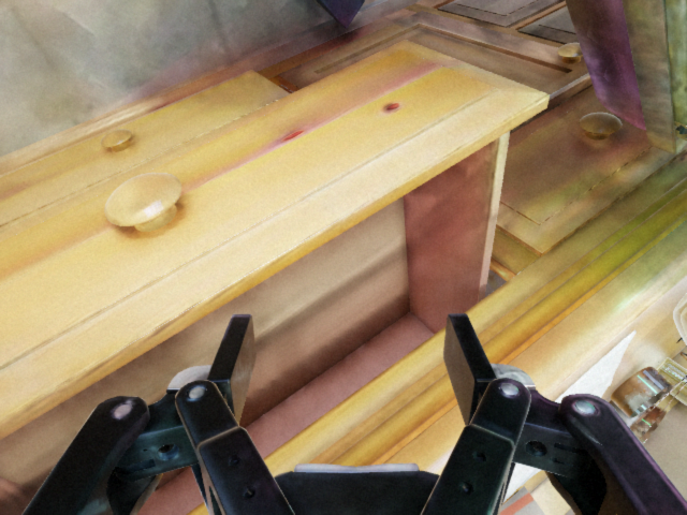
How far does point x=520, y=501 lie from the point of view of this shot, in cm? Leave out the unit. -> 48.2
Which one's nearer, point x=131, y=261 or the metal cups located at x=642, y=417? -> point x=131, y=261
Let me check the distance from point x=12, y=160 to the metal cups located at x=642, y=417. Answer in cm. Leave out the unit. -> 101.9
